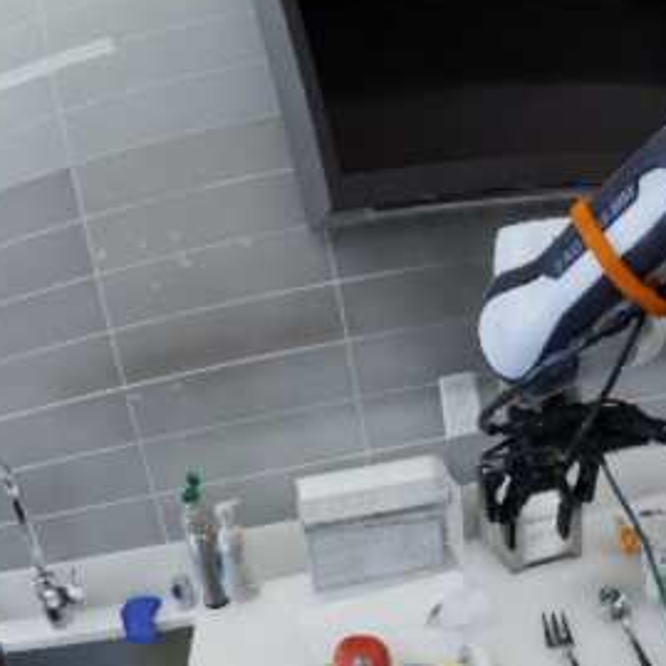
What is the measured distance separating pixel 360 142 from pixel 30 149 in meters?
0.57

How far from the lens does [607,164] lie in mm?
736

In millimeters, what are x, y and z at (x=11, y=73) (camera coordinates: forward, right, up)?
(943, -549, 510)

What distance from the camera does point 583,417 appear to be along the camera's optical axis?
51.1cm

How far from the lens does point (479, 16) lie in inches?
40.05

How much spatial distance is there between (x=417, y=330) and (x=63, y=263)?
626mm

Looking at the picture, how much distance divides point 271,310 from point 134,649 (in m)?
0.66

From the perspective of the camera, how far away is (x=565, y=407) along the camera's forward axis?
55.5 centimetres

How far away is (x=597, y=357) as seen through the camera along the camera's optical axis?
1.424 feet

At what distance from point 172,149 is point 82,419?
502 mm

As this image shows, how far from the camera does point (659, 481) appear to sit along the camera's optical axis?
44.85 inches

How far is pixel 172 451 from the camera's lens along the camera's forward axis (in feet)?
3.40

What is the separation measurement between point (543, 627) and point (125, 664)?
2.455ft

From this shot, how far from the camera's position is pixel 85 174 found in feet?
3.21

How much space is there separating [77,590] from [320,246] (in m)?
0.75

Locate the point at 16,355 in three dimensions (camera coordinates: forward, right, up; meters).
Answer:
(0.987, -0.562, -0.019)

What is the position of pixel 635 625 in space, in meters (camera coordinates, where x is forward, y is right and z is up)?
(0.734, 0.454, -0.386)

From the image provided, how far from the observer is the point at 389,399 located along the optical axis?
107.4cm
